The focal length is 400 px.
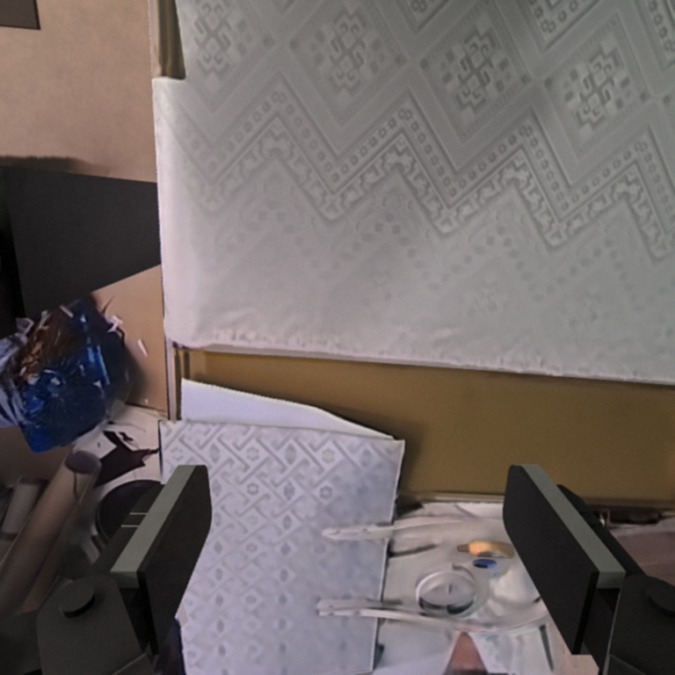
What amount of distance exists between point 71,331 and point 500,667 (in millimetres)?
1313

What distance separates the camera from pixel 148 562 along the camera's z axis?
7.8cm

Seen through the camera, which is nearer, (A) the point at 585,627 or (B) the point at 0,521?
(A) the point at 585,627

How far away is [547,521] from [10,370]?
54.43 inches

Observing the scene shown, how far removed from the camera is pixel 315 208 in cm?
36.9

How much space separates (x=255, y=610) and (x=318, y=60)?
2.082 feet

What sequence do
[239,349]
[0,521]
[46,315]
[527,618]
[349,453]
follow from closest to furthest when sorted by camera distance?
[239,349] → [349,453] → [527,618] → [46,315] → [0,521]

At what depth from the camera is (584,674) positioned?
1.721 feet

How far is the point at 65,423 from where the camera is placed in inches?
46.62

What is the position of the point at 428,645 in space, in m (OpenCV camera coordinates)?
(0.133, 0.451, 0.583)

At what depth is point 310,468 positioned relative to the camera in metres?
0.449

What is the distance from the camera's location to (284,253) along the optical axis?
0.381 metres

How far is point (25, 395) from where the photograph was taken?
1144 millimetres

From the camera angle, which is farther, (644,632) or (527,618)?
(527,618)

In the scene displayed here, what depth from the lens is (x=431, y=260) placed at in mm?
389

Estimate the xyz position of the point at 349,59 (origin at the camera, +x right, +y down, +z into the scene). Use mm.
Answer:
(10, -232, 331)

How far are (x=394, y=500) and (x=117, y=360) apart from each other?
45.14 inches
